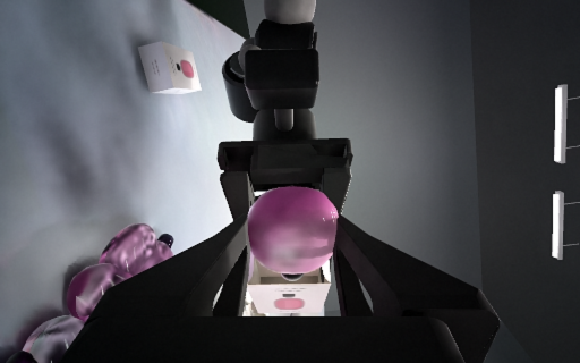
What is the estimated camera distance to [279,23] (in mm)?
327

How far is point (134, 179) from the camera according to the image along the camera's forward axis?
298 mm

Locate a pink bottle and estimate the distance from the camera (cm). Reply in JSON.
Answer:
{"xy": [306, 235], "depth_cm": 12.2}

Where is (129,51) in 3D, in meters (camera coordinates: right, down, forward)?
(-0.160, -0.129, 0.323)

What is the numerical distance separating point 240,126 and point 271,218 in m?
0.590

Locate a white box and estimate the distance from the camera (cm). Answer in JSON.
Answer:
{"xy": [170, 69], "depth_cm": 34.2}

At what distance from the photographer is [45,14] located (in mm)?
228

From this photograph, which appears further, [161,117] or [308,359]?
[161,117]

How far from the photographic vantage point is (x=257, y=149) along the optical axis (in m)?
0.237

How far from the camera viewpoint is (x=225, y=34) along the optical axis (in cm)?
68.4

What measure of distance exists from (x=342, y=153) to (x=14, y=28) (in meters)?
0.231

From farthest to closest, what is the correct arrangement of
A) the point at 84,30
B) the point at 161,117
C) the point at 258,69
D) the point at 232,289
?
1. the point at 161,117
2. the point at 84,30
3. the point at 258,69
4. the point at 232,289

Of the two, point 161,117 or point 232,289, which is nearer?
point 232,289

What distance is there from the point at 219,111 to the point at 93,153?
0.328 metres

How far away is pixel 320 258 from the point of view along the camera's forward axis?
141 millimetres

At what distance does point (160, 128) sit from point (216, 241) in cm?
29.5

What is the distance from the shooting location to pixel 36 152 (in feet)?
0.671

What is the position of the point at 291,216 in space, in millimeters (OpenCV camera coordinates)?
(1, 13, 118)

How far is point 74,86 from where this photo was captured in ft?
0.799
